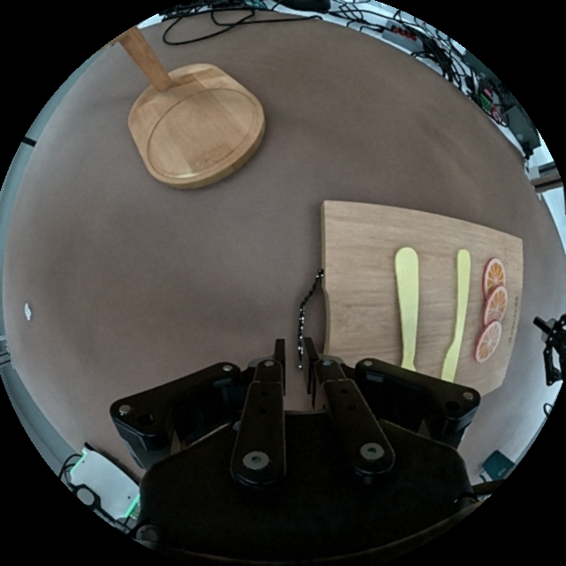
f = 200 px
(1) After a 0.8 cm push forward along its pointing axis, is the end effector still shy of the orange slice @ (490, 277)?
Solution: yes
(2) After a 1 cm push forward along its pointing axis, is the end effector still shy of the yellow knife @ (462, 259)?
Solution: yes
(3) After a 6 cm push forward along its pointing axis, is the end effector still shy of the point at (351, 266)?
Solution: no
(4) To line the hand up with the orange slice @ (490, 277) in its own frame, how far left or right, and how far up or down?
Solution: right 23.0 cm, up 5.2 cm
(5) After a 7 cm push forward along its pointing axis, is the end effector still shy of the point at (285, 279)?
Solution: no
